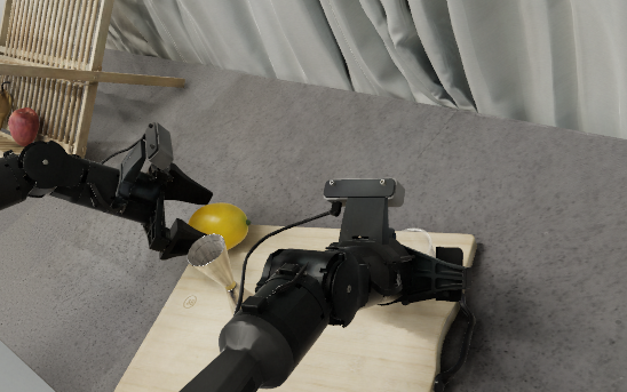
Operator: When you look at this picture and think about how far things are from the camera, which would you say is nearer, the apple seen at 17,122 or point 293,148?
Robot: point 293,148
Operator: What's the distance between the silver metal jigger seen at 209,252 and point 359,168 in inches? Just the number.
Robot: 11.2
Operator: What is the depth value of point 104,281 in inches? Just the number.
Robot: 39.8
Operator: depth from camera for point 539,164
Use inches. Just the number.
Robot: 34.4
Operator: Which one's nearer, the silver metal jigger seen at 209,252 or point 248,158?
Robot: silver metal jigger seen at 209,252
